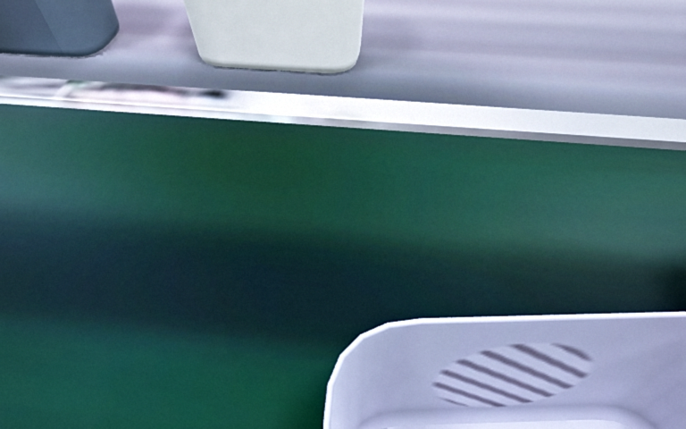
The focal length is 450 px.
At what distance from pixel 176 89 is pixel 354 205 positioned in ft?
0.87

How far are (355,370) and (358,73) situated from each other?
1.342ft

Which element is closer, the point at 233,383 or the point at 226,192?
the point at 233,383

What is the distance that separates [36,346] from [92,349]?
0.04 meters

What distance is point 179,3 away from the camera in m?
0.66

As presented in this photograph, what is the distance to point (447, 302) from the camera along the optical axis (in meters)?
0.34

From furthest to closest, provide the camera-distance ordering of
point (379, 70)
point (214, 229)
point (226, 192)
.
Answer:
point (379, 70)
point (226, 192)
point (214, 229)

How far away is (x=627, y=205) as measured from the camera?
40.0cm

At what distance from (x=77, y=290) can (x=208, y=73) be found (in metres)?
0.30

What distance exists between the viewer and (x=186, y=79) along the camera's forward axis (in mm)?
526

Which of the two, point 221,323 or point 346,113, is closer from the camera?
point 221,323

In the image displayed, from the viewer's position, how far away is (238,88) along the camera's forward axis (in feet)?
1.69

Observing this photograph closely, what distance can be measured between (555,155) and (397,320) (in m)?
0.25

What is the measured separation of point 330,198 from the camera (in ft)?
1.32

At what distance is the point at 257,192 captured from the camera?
40.9cm

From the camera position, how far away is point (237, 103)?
0.49 metres

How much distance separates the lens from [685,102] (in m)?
0.50

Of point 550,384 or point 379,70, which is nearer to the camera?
point 550,384

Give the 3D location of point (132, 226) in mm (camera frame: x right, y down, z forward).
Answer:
(-180, 10, 382)

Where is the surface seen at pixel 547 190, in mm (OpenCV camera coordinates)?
(188, -22, 412)

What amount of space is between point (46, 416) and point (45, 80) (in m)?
0.41

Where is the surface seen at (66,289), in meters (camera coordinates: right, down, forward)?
(-0.211, 0.057, 0.341)

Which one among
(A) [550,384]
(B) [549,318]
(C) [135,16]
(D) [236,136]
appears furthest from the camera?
(C) [135,16]
